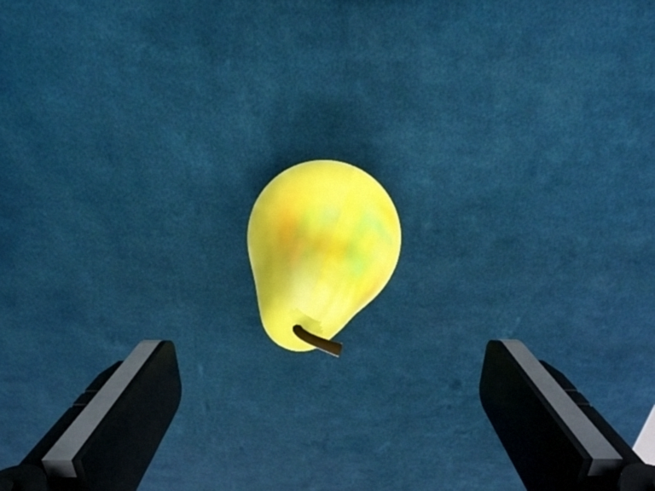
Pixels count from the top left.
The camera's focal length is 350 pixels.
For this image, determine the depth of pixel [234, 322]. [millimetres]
about 226 millimetres
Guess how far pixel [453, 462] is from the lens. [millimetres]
about 272 millimetres
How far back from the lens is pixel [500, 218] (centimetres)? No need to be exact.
about 20 centimetres
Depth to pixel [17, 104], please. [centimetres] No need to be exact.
about 18 centimetres
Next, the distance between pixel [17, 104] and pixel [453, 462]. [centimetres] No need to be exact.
about 36 centimetres
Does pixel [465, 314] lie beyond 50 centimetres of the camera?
no
